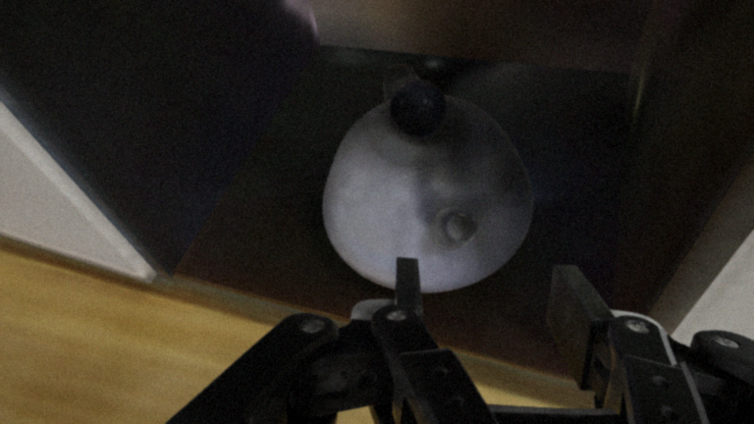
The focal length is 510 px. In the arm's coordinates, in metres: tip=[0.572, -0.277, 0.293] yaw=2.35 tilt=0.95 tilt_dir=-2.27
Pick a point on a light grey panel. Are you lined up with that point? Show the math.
Light grey panel: at (69, 222)
Where the gripper would land if lowered straight down: below the picture
Error right in the picture: about -0.239 m
Error up in the picture: about 0.088 m
Picture right, in the arm's axes = (cos(yaw), sin(yaw)) = (cos(2.35), sin(2.35)) = (-0.703, 0.711)
Picture up, in the arm's axes = (-sin(yaw), cos(yaw)) = (-0.711, -0.703)
Move = error right * picture right + error up * picture up = -0.239 * (-0.703, 0.711) + 0.088 * (-0.711, -0.703) = (0.105, -0.232) m
New position = tip + move = (0.572, -0.277) + (0.105, -0.232) = (0.677, -0.509) m
Distance to move = sqrt(0.105^2 + (-0.232)^2) = 0.255 m
Lined up (within 0.02 m)? 0.255 >= 0.02, so no
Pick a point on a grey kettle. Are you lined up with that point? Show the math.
Grey kettle: at (438, 214)
Where the gripper would land if lowered straight down: below the picture
Error right in the picture: about -0.014 m
Error up in the picture: about 0.074 m
Picture right, in the arm's axes = (cos(yaw), sin(yaw)) = (cos(2.35), sin(2.35)) = (-0.703, 0.711)
Picture up, in the arm's axes = (-sin(yaw), cos(yaw)) = (-0.711, -0.703)
Move = error right * picture right + error up * picture up = -0.014 * (-0.703, 0.711) + 0.074 * (-0.711, -0.703) = (-0.043, -0.062) m
New position = tip + move = (0.572, -0.277) + (-0.043, -0.062) = (0.529, -0.339) m
Distance to move = sqrt((-0.043)^2 + (-0.062)^2) = 0.075 m
Lined up (within 0.02 m)? 0.075 >= 0.02, so no
